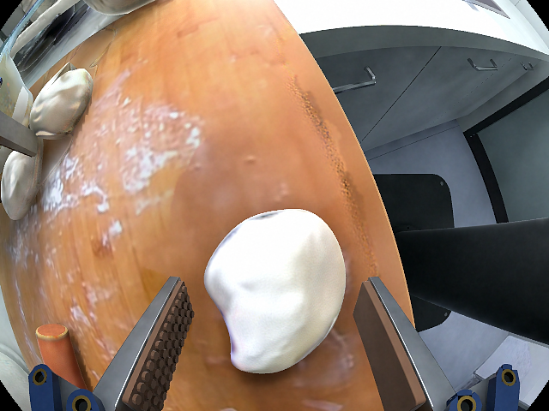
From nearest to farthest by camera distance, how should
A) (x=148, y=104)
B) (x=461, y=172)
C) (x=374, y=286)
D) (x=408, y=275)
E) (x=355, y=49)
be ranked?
(x=374, y=286), (x=148, y=104), (x=355, y=49), (x=408, y=275), (x=461, y=172)

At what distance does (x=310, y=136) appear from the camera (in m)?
0.120

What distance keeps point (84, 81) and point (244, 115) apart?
142 millimetres

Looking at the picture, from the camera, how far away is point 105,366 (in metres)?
0.100

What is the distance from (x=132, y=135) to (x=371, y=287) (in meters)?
0.157

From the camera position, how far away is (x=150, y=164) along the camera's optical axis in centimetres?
11.9

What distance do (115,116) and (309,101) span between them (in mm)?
135

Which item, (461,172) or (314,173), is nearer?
(314,173)

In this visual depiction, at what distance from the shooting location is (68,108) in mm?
106

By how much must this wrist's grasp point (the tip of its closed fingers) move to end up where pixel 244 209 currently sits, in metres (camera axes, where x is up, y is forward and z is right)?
(0.034, 0.022, -0.016)

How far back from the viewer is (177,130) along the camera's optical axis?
0.398 feet

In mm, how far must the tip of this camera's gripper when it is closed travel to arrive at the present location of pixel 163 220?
71

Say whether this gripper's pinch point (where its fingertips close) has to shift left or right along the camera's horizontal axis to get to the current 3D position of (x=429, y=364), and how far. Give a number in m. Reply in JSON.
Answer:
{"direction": "right", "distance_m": 0.043}

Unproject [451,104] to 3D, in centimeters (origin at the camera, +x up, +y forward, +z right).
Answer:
(38.2, 60.2, 67.2)

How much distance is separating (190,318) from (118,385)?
0.047m

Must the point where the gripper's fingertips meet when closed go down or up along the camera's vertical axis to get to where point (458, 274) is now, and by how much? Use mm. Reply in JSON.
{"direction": "down", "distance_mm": 66}

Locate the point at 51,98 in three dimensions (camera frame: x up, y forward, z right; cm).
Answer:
(8.1, 9.4, -16.7)

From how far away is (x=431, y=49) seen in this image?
245 millimetres

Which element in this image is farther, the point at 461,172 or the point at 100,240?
the point at 461,172

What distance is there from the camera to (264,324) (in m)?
0.075

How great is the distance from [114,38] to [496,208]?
1735 mm

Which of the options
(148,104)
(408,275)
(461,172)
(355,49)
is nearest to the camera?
(148,104)

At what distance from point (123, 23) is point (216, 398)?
0.338 m

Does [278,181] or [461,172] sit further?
[461,172]

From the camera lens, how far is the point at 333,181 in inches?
4.58

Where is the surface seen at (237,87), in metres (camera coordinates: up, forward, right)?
(0.073, 0.125, -0.023)

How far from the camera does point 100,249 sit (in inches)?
4.40
